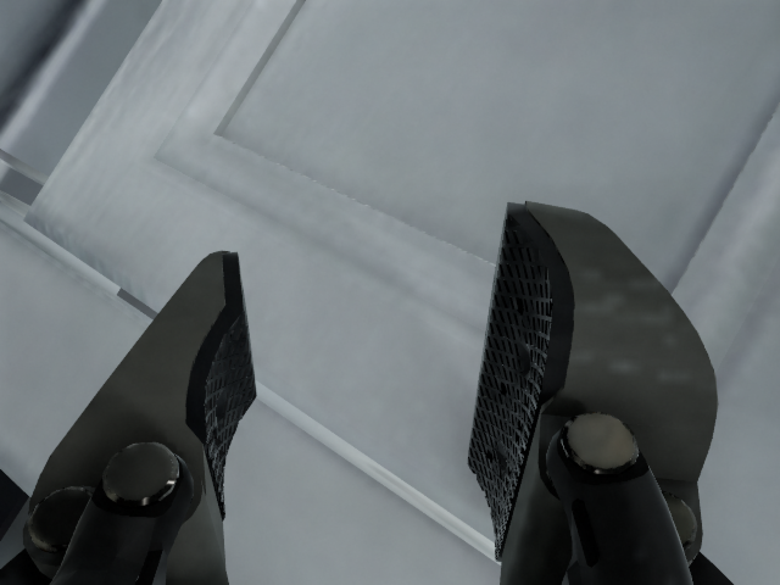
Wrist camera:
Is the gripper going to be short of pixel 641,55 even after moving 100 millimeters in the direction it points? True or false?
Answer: False
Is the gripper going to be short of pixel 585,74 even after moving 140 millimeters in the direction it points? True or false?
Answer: False
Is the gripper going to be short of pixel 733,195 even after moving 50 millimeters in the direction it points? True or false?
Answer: False
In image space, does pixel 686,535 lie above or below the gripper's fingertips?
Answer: Below
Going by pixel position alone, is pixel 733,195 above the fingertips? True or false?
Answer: True
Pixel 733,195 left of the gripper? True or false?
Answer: False
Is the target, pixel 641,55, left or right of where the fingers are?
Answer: Right
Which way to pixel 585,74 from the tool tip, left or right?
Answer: Right
